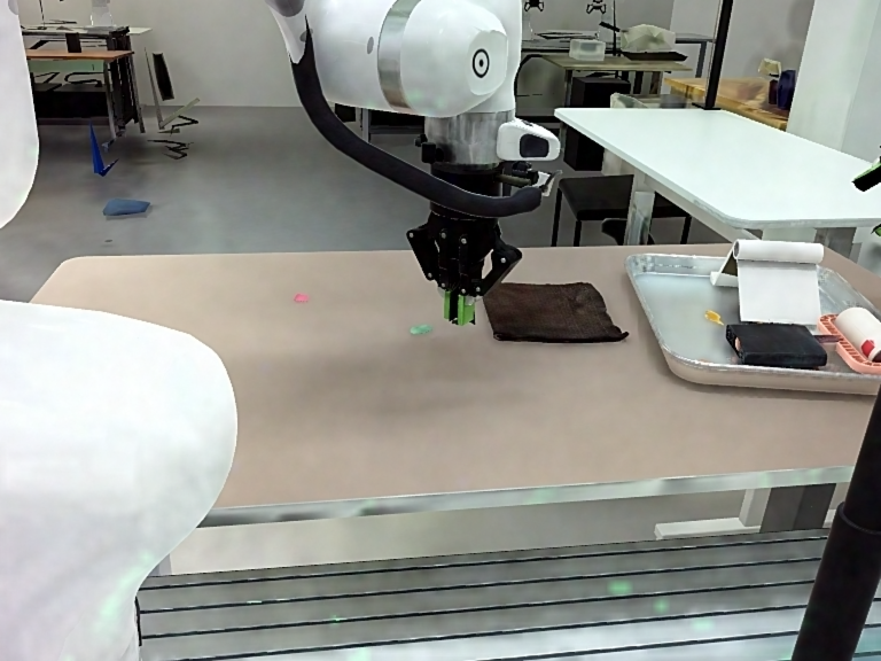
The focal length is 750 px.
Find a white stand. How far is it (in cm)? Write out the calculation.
Pixel: (780, 285)
Edges: (710, 278), (817, 284)
Size in the image = √((817 − 710)² + (284 − 278)²) = 107 px
Real size ≈ 14.5 cm
Distance = focal length × real size ÷ size in the image = 750 × 14.5 ÷ 107 = 101.6 cm
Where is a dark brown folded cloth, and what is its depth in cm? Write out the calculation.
Pixel: (540, 316)
Edges: (486, 312), (606, 312)
Size in the image = 606 − 486 = 120 px
Real size ≈ 15.5 cm
Distance = focal length × real size ÷ size in the image = 750 × 15.5 ÷ 120 = 96.9 cm
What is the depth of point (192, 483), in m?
0.316
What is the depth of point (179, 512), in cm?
31.6
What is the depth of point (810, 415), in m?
0.764
